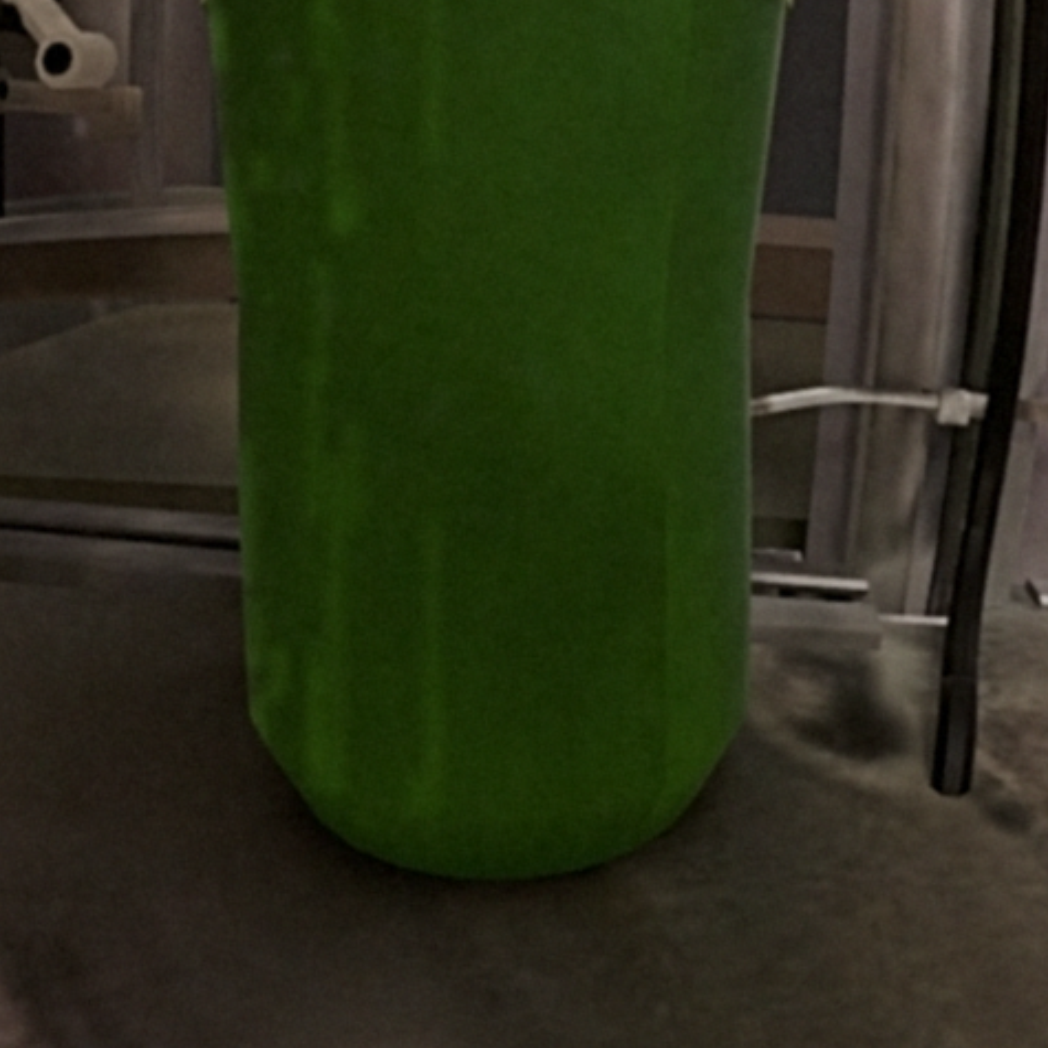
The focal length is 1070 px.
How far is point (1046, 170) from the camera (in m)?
0.155
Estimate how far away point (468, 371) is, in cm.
8.7
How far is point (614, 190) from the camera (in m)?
0.084
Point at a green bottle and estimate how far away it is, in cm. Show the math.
Location: (475, 678)
Opposite edges: (236, 287), (749, 287)
Apparent size = 749 − 236 = 513 px
Physical size ≈ 4.9 cm
Distance from the camera = focal length × physical size ÷ apparent size = 1070 × 4.9 ÷ 513 = 10.2 cm
